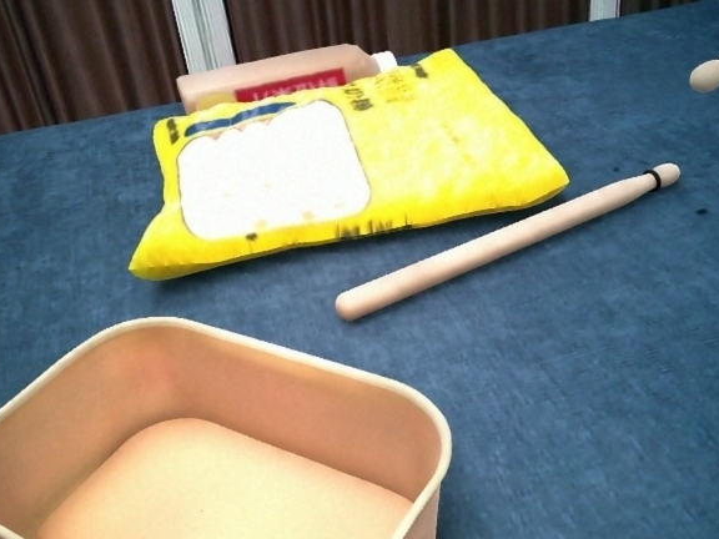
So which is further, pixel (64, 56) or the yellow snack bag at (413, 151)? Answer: Pixel (64, 56)
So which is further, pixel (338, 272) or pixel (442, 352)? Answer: Pixel (338, 272)
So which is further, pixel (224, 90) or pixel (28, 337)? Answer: Pixel (224, 90)
